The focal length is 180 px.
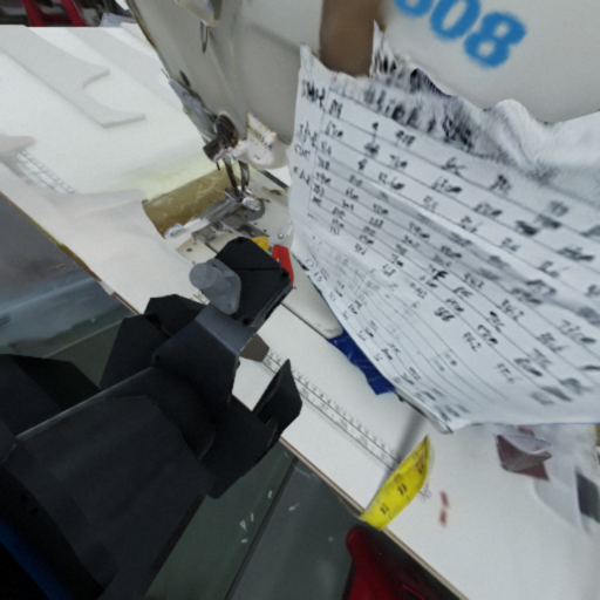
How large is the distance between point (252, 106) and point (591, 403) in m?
0.252

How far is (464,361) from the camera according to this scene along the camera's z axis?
0.106 meters

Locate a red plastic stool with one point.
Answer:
[370, 580]

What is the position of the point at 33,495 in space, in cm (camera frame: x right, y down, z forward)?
(-6.6, 4.8, 4.5)

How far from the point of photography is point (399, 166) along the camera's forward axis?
9.0cm

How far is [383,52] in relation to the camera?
0.070 meters

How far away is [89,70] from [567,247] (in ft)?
2.259

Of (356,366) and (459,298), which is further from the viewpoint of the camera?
(356,366)

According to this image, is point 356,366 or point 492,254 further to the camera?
point 356,366

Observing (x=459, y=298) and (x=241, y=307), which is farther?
(x=459, y=298)

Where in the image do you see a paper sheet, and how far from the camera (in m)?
(484, 254), 0.087 m

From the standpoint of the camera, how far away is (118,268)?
200 mm

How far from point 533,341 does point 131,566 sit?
16.5 centimetres

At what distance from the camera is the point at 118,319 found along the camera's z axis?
0.821 m

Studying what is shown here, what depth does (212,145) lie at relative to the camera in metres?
0.155

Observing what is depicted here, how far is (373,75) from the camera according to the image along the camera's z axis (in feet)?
0.252

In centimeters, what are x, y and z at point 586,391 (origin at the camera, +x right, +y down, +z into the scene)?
(12.3, 4.0, 7.8)

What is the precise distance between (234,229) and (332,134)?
0.202 metres

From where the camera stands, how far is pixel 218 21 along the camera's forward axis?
97 millimetres
